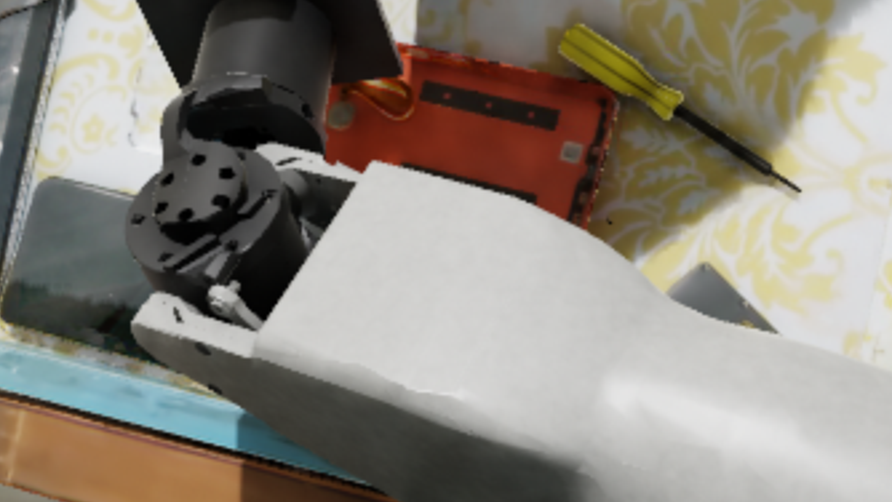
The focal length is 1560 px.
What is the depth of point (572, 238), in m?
0.542
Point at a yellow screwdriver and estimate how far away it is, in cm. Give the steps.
Location: (642, 86)
Endpoints: (564, 34), (801, 192)
Size in the image = sqrt((801 - 564)^2 + (192 - 34)^2) = 285 px
Physical size: about 12.4 cm
Distance = focal length * physical size / size in the image = 1560 * 12.4 / 285 = 67.9 cm
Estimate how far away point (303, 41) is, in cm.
64.5
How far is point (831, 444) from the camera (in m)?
0.484
